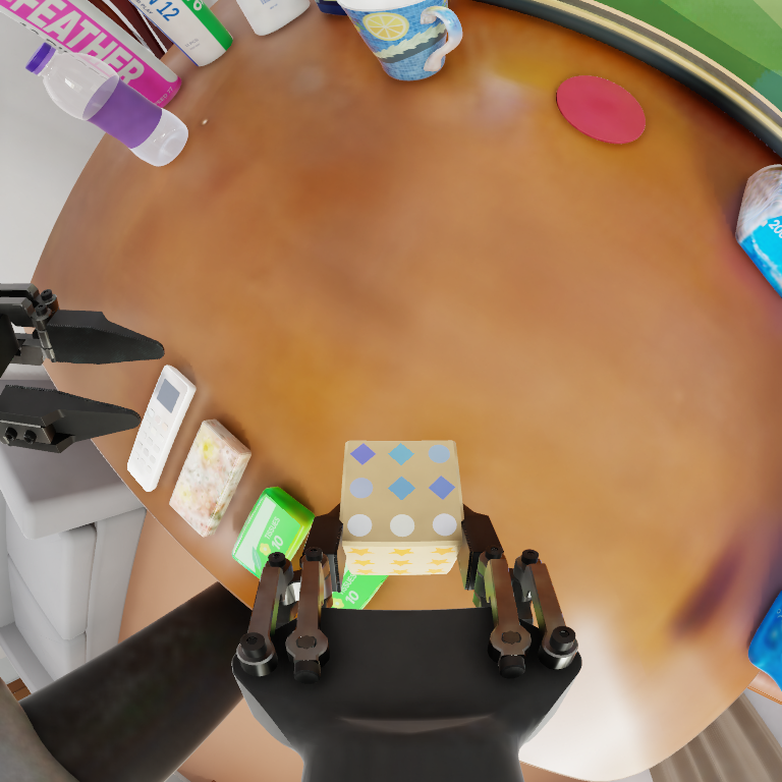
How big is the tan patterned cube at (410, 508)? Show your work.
Physical size: about 5.3 cm
Edges: (340, 508), (463, 508)
Size in pixels = 463 - 340 = 123 px
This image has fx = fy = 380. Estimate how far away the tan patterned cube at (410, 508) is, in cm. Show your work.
Depth = focal length * physical size / size in pixels = 380 * 5.3 / 123 = 16.4 cm
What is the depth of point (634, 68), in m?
0.23
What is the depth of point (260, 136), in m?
0.32
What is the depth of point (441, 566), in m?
0.17
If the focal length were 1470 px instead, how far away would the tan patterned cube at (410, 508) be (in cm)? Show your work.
Depth = focal length * physical size / size in pixels = 1470 * 5.3 / 123 = 63.3 cm
